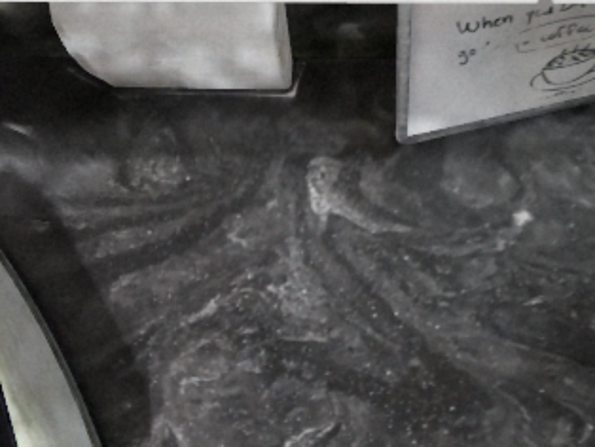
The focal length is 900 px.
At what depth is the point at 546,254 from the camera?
69.1 cm

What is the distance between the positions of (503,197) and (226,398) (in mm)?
267

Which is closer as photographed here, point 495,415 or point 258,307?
point 495,415

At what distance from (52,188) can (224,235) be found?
0.481 feet

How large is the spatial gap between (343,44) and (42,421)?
39.8 cm

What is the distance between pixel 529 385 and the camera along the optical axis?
0.649 metres

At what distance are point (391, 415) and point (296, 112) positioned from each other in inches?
10.47

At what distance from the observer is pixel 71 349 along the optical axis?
0.684 meters

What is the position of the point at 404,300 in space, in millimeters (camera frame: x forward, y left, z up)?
(683, -81, -58)

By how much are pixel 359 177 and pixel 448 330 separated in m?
0.146

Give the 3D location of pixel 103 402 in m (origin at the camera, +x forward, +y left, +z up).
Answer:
(0.666, 0.140, -0.130)

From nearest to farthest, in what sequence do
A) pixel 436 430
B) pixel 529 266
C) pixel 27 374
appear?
pixel 27 374 → pixel 436 430 → pixel 529 266

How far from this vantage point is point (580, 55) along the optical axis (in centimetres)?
68.9

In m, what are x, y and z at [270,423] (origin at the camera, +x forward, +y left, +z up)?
(0.651, 0.020, -0.144)

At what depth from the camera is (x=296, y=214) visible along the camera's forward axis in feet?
2.360

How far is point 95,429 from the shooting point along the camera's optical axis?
2.158 ft

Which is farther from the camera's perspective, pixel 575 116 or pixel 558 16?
pixel 575 116

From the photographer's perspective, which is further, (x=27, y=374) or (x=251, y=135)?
(x=251, y=135)

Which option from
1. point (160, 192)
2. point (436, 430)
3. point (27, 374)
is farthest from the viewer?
point (160, 192)

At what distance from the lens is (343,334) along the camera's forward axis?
0.675m

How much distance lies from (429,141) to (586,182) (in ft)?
0.432

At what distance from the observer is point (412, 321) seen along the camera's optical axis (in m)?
0.676

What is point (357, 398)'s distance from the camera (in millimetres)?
654
